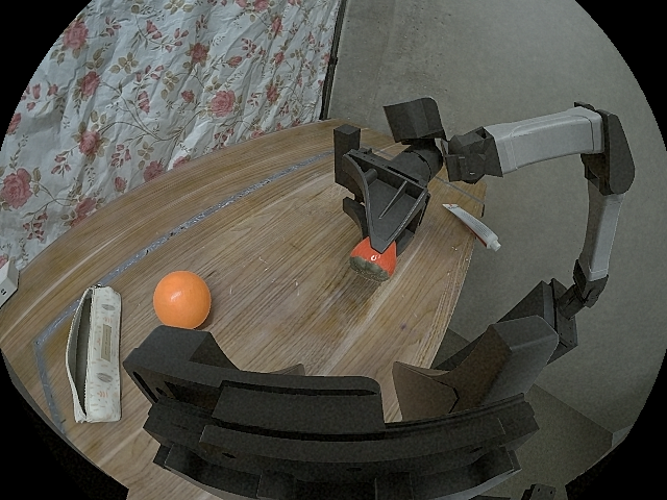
checking depth order, the white toothpaste tube seen at (473, 226) or the orange seen at (175, 297) nearer the camera? Answer in JSON.
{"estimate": "orange"}
Please report the distance between the lens and the white pencil case seen at (102, 376). Report lengths in m. Answer in JSON.
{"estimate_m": 0.161}
If you stretched a string from the white toothpaste tube seen at (473, 226) straight to the red toy strawberry seen at (361, 260), how long would it be (m)? Answer in JSON.
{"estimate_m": 0.431}
Say which is more distant from the camera: the point at (487, 119) or the red toy strawberry seen at (361, 260). Answer in JSON.
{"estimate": "point at (487, 119)"}
Can you see whether the point at (566, 222) or the point at (523, 93) is farther from the camera? Answer in JSON.
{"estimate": "point at (566, 222)"}
